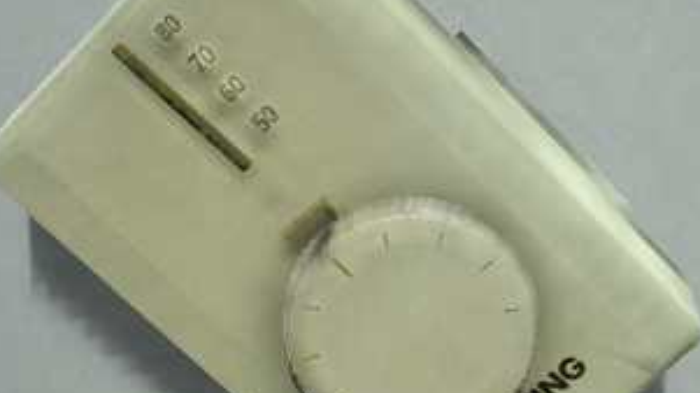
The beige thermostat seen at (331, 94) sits 25.0 centimetres from the camera.
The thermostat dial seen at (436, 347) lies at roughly 25.6 centimetres from the camera.
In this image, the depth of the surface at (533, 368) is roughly 26.4 centimetres.
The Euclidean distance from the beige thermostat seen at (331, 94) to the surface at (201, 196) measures 2.9 centimetres.
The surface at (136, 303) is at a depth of 26.4 centimetres.
